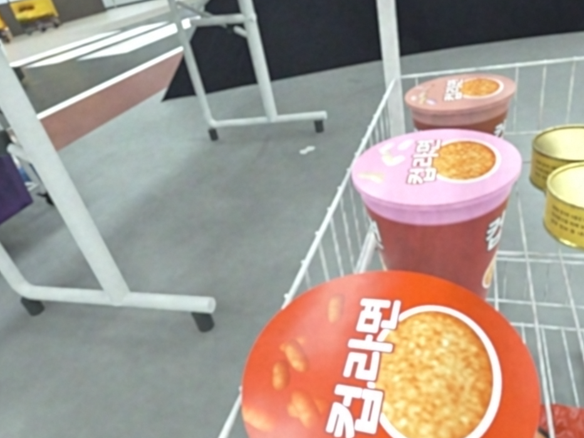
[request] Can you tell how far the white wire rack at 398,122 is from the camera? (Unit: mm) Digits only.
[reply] 497
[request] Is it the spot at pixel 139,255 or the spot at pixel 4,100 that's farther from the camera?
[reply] spot at pixel 139,255
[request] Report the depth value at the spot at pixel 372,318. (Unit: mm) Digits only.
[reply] 175
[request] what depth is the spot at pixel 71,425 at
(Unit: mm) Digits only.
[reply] 688
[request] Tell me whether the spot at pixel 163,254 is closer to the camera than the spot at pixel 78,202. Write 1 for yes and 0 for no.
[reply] 0
